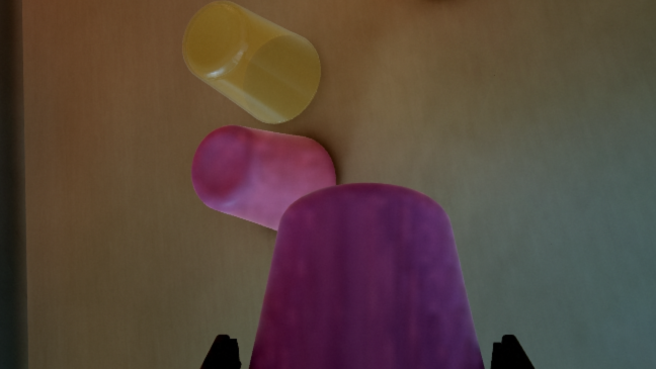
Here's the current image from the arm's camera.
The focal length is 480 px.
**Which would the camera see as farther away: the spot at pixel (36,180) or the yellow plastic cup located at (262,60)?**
spot at pixel (36,180)

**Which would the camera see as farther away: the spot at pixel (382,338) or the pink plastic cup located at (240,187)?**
pink plastic cup located at (240,187)

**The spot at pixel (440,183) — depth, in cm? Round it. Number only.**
32

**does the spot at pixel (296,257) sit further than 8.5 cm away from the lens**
Yep

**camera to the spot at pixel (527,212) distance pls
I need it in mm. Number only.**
290

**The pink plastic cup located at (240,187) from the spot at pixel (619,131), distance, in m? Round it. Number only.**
0.22

